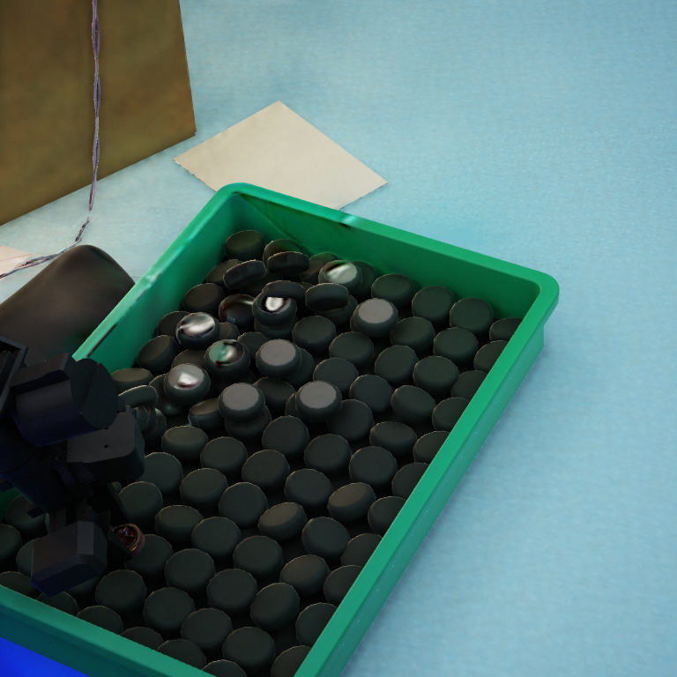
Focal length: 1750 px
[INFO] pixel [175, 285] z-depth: 1.76 m
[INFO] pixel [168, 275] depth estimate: 1.74 m
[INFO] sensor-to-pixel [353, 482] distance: 1.60 m
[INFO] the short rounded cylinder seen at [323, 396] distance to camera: 1.63 m
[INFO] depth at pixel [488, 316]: 1.72 m
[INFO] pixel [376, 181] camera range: 1.93 m
